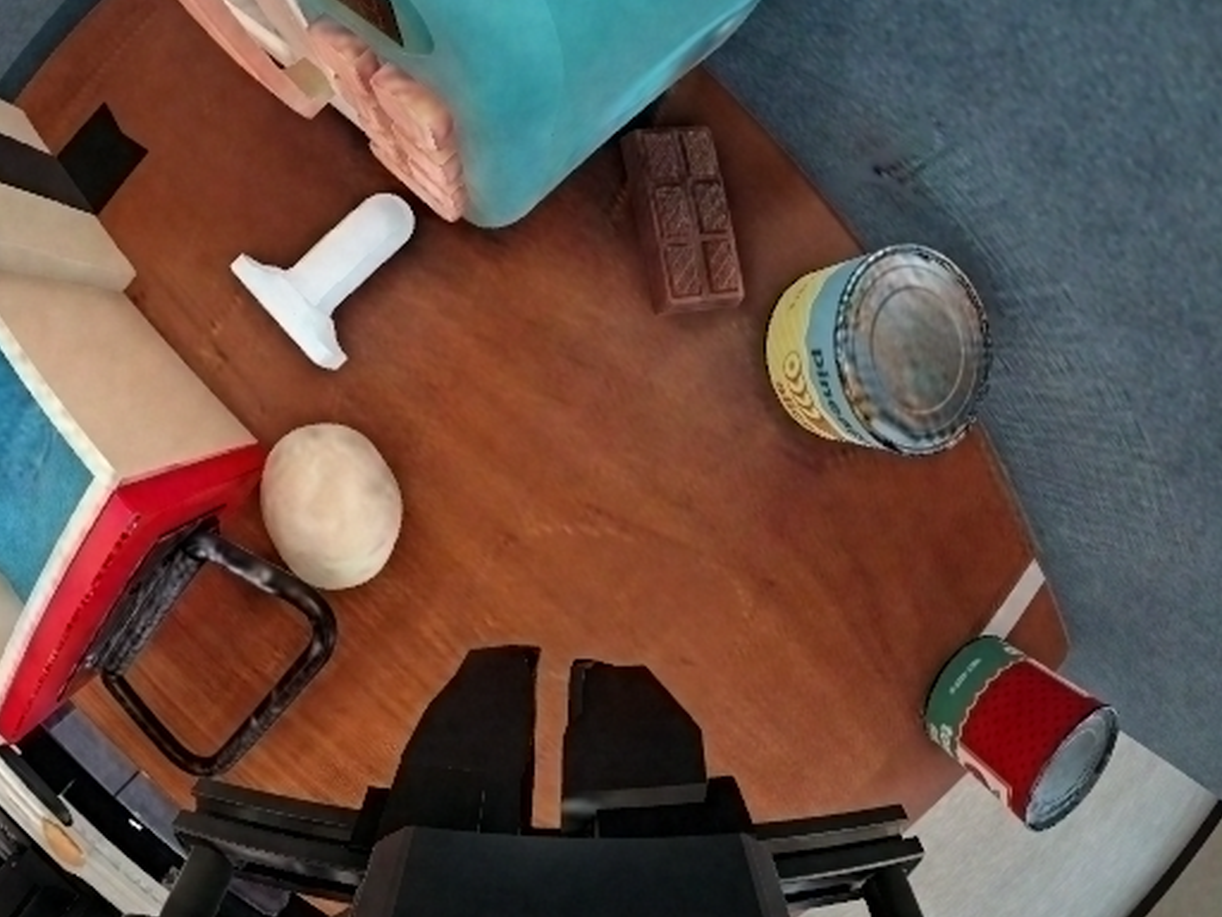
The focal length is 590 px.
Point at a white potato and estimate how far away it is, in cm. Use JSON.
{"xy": [325, 521], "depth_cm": 16.7}
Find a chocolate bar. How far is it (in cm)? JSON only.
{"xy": [671, 239], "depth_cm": 17.8}
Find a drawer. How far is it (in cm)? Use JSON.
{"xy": [108, 404], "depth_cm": 12.8}
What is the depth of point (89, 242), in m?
0.16
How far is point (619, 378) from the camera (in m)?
0.20
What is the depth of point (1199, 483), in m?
0.10
